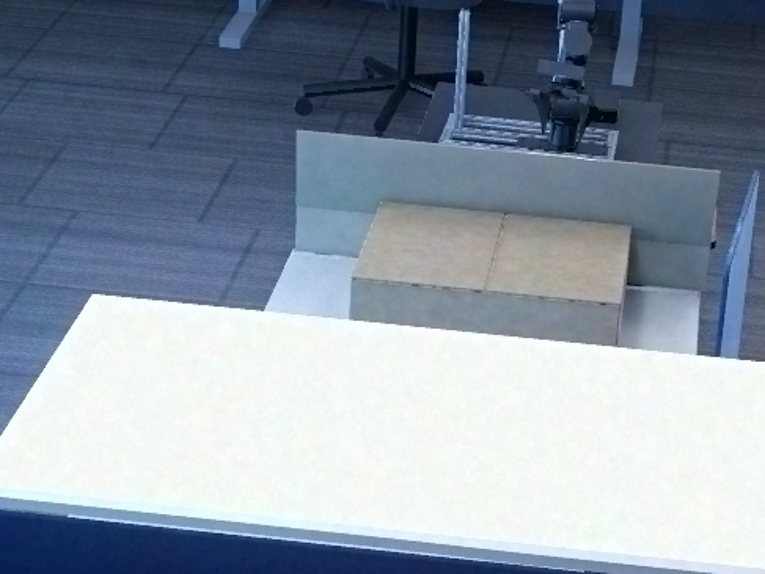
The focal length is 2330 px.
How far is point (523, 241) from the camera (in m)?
4.496
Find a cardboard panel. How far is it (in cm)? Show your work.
Position in the image: (680, 194)
Endpoints: (296, 189), (711, 230)
Size in the image = sqrt((711 - 296)^2 + (230 - 189)^2) = 417 px
Physical size: about 82.6 cm
Distance = focal length * physical size / size in the image = 2330 * 82.6 / 417 = 461.5 cm
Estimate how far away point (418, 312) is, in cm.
430.6
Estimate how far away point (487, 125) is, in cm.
522.3
